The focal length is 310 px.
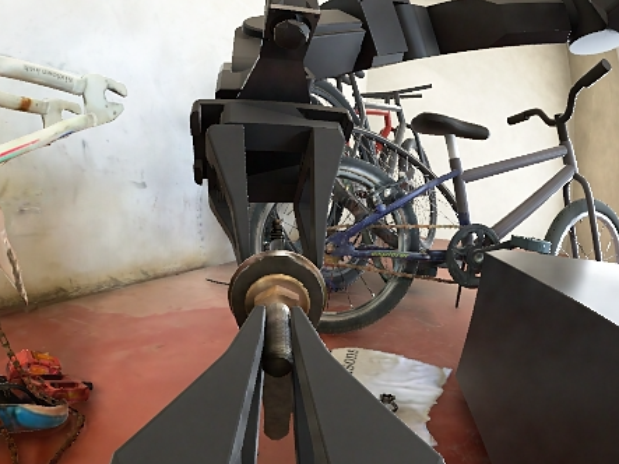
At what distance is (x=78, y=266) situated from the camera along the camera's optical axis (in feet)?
2.20

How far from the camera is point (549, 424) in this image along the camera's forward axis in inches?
7.10

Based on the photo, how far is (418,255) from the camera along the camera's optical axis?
24.44 inches

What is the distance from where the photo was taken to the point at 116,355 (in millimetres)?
459

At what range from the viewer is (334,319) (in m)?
0.66

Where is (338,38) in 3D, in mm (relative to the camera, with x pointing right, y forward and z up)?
(34, 296, 209)

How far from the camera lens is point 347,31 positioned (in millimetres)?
299

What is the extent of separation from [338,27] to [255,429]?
0.35m

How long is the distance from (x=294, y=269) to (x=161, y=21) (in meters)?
1.04

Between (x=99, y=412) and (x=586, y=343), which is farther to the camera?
(x=99, y=412)

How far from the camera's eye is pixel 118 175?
2.475 feet

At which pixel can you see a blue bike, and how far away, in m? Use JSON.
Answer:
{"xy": [415, 264], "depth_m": 0.638}

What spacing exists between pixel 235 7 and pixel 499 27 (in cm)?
108.7

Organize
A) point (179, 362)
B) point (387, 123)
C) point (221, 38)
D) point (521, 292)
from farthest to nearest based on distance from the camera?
1. point (387, 123)
2. point (221, 38)
3. point (179, 362)
4. point (521, 292)

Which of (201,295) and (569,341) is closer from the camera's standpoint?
(569,341)

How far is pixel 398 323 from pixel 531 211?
1.406 feet

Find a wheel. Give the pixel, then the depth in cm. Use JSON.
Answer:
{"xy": [404, 153], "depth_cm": 113.8}

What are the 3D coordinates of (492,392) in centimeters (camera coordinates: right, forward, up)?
(22.7, 30.6, -19.2)

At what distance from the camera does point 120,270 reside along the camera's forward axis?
797 mm
